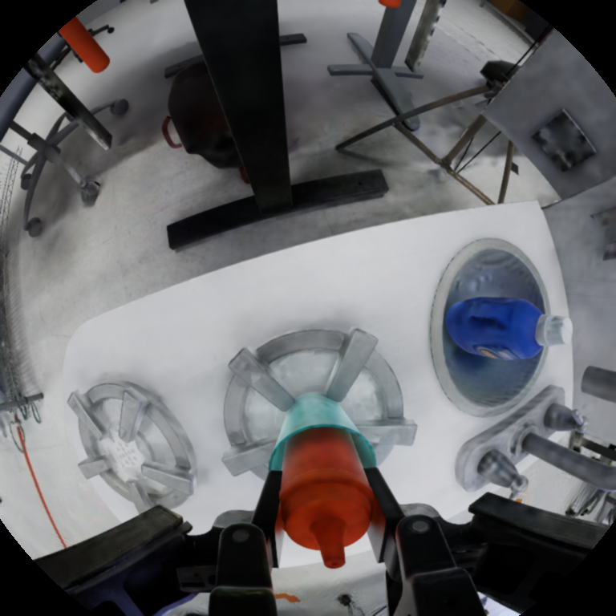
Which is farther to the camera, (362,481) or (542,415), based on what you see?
(542,415)

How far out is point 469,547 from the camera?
3.6cm

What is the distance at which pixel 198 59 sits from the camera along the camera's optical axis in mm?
627

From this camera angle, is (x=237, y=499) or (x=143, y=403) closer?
(x=143, y=403)

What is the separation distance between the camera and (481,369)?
0.231 m

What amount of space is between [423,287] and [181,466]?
239mm

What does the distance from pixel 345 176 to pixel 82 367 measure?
67.4 cm

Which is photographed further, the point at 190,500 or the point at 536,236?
the point at 536,236

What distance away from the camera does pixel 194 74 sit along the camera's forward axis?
11.05 inches

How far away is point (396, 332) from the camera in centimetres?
18.3

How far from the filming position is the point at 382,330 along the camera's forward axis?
0.599 feet

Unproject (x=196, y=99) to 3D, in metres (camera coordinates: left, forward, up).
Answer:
(0.205, 0.333, 0.383)

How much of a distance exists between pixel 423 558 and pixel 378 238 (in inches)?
7.42

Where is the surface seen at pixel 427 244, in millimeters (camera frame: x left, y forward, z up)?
(-96, 186, 51)

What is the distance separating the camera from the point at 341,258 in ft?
0.602

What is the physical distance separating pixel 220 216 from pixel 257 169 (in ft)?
0.772

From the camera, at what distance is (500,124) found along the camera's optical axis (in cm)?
27.5
